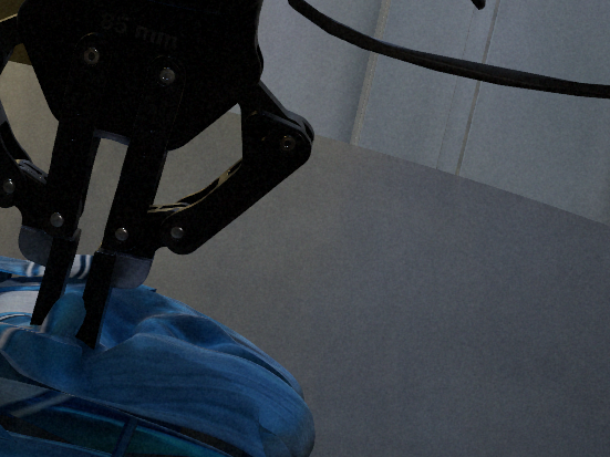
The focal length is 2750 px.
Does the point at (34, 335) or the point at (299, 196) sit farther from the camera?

the point at (299, 196)

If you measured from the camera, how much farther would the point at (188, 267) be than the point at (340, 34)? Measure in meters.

about 0.4 m

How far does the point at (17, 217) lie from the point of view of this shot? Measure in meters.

about 1.3 m

